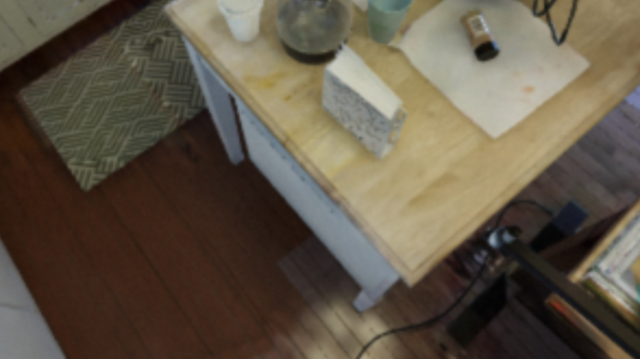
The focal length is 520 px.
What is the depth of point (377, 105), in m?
0.852
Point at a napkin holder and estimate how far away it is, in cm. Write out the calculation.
Pixel: (388, 103)
Opposite edges: (332, 61), (396, 116)
Size in the image = √((396 − 332)² + (116 − 61)²) = 84 px
Real size ≈ 14.3 cm
Distance = focal length × real size ÷ size in the image = 520 × 14.3 ÷ 84 = 88.5 cm
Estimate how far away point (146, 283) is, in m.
1.820
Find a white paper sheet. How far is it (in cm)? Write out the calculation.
Pixel: (501, 88)
Opposite edges: (437, 6), (541, 102)
Size in the image = √((541 − 437)² + (102 − 6)²) = 142 px
Real size ≈ 28.7 cm
Distance = focal length × real size ÷ size in the image = 520 × 28.7 ÷ 142 = 105.1 cm
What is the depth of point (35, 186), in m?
2.013
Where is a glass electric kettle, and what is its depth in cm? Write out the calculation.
Pixel: (310, 5)
Opposite edges: (277, 0), (352, 0)
Size in the image = 352 − 277 = 75 px
Real size ≈ 14.0 cm
Distance = focal length × real size ÷ size in the image = 520 × 14.0 ÷ 75 = 97.1 cm
